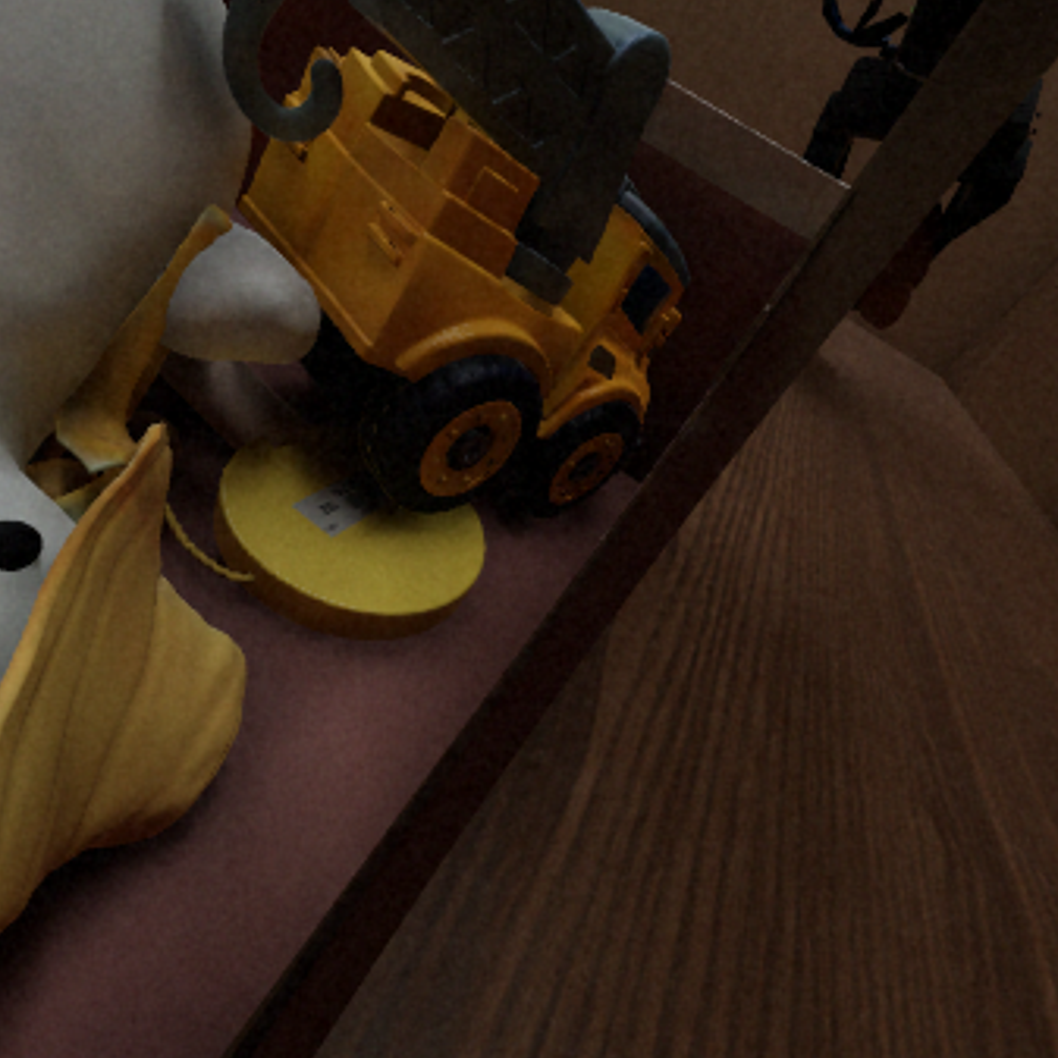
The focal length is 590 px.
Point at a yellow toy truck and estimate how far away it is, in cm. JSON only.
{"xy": [428, 299], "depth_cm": 8.6}
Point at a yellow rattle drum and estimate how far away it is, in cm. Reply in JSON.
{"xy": [318, 535], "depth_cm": 10.0}
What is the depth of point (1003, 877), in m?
0.133
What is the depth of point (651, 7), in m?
0.829
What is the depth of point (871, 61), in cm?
36.2
